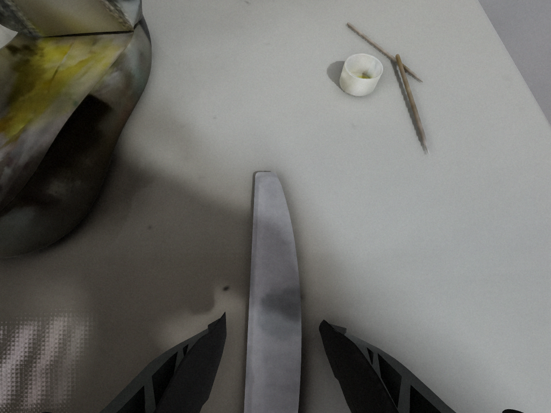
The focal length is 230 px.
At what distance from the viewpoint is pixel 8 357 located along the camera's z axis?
0.399ft

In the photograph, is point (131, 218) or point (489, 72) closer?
point (131, 218)

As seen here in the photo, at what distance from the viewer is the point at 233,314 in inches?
5.13

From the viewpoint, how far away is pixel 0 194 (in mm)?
127

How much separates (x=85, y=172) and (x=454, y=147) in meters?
0.264

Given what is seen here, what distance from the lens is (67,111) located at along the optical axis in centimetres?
15.6

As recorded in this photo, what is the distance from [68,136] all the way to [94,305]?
10.1 cm

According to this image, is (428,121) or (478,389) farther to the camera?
(428,121)

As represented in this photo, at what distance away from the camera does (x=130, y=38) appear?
0.190 meters

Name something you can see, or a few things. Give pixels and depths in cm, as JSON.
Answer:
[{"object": "grey nail file", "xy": [266, 343], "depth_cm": 12.1}, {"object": "wooden stick", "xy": [398, 61], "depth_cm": 20.2}, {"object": "white bottle cap", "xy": [367, 71], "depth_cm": 19.8}]

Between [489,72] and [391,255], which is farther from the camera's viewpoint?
[489,72]

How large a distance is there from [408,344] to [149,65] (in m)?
0.283

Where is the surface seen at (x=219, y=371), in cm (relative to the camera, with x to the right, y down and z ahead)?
(-3.0, 8.8, 12.0)

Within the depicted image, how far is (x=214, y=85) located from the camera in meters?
0.196

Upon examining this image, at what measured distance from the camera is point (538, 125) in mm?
184

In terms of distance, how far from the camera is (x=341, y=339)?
88 millimetres

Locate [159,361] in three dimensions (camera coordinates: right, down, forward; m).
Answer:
(-0.039, 0.051, 0.075)

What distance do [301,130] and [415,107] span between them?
95 millimetres
